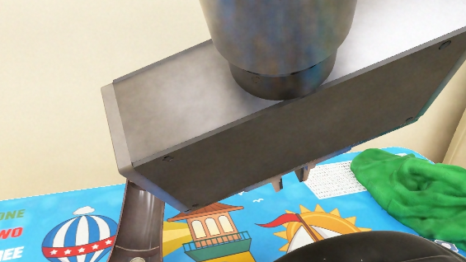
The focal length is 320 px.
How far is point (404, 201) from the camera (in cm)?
36.7
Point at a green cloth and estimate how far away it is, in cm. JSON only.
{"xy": [405, 187], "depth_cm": 37.7}
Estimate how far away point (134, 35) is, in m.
0.402
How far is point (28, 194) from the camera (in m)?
0.463
